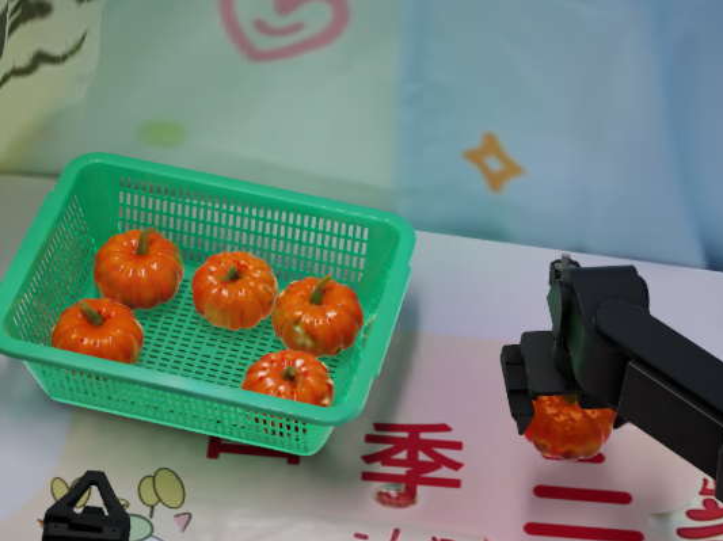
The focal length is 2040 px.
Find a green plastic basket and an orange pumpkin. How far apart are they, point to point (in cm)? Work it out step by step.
Green plastic basket: pixel (365, 362), depth ≈ 183.2 cm
Orange pumpkin: pixel (149, 256), depth ≈ 196.7 cm
Difference across the image ≈ 23.4 cm
Depth difference = 196.7 - 183.2 = 13.5 cm
Straight-line distance = √(difference across the image² + depth difference²) = √(23.4² + 13.5²) = 27.0 cm
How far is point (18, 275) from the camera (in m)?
1.87
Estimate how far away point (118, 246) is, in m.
1.97
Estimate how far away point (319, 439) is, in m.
1.86
